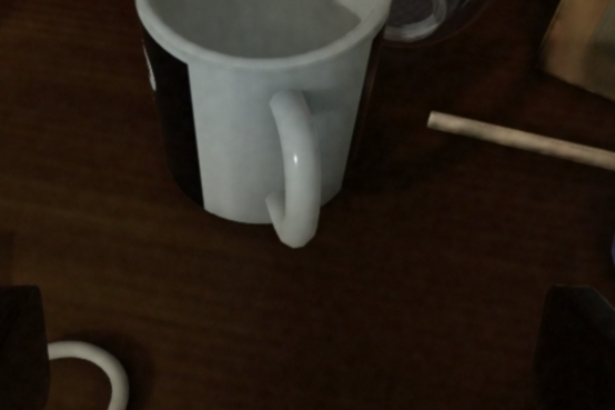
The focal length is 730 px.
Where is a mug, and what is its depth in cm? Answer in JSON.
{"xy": [281, 20], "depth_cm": 28.7}
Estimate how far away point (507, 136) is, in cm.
29.3
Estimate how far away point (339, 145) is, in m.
0.251
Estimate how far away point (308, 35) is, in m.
0.288
